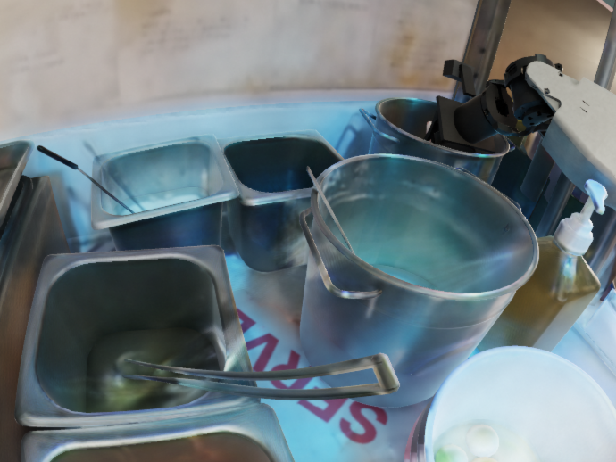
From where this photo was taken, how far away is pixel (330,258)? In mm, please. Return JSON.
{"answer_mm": 292}
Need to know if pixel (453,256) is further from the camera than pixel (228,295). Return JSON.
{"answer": true}
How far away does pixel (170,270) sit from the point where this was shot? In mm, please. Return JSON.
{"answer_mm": 325}
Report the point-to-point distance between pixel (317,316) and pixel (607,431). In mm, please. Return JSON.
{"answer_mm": 281}
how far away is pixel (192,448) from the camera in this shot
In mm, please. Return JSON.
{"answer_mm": 207}
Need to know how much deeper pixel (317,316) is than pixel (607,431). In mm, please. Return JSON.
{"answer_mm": 144}
